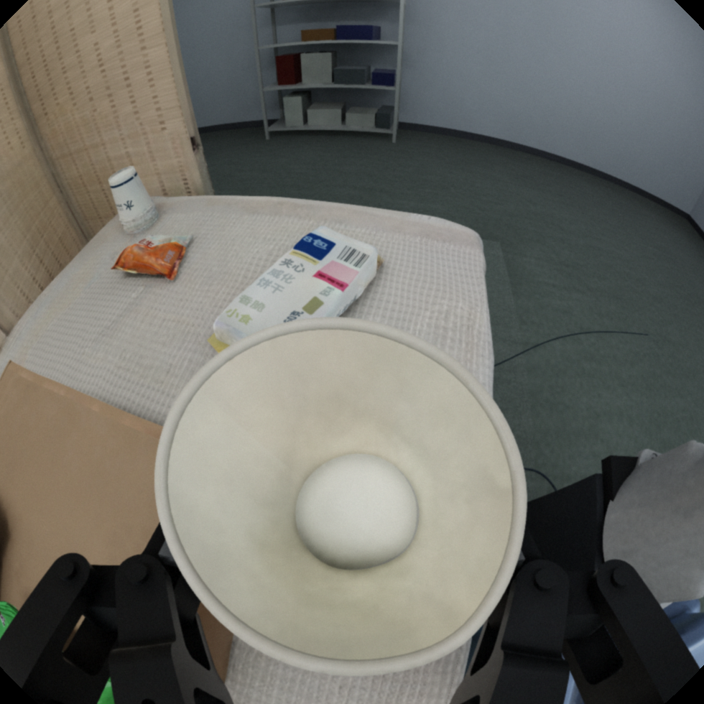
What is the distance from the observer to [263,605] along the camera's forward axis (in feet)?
0.166

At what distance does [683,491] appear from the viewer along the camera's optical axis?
144 millimetres

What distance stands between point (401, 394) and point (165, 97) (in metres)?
0.692

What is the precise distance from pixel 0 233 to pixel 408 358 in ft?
2.472

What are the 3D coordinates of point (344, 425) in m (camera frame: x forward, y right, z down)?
(0.114, -0.003, 0.026)

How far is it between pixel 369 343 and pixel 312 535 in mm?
89

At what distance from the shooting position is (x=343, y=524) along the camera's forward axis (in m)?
0.120

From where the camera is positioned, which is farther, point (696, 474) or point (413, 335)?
point (696, 474)

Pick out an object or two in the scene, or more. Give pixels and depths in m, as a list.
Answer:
- white paper cup (355, 476): 0.131 m
- orange snack bag (145, 256): 0.396 m

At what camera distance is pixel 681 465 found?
16.6cm

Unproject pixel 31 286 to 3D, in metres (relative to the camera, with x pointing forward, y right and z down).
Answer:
(0.431, -0.656, -0.132)

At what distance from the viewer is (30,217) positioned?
42.9 centimetres

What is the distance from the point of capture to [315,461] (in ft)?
0.424

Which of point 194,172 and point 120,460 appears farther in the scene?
point 194,172

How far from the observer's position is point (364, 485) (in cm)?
12.9

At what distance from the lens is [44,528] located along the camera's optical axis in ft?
0.392

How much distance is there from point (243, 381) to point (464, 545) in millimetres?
67

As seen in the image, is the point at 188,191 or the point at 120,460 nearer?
the point at 120,460
